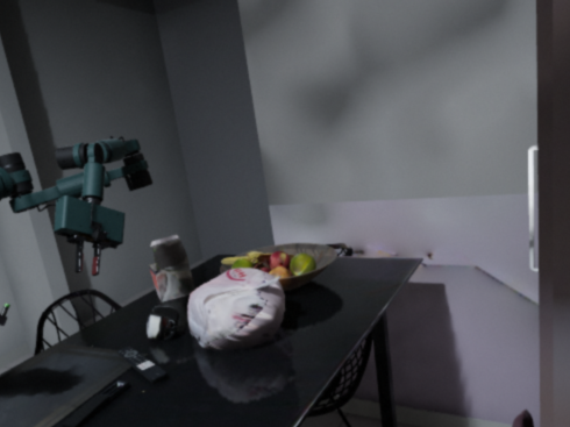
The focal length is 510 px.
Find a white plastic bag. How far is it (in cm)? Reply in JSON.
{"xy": [239, 293], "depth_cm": 115.6}
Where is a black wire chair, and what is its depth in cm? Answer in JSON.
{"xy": [369, 340], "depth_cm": 163.2}
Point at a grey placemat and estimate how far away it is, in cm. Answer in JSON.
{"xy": [5, 404], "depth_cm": 109.4}
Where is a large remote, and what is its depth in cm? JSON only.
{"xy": [161, 375], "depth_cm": 108.2}
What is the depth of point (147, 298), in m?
1.632
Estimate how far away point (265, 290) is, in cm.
120.5
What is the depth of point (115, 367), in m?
1.183
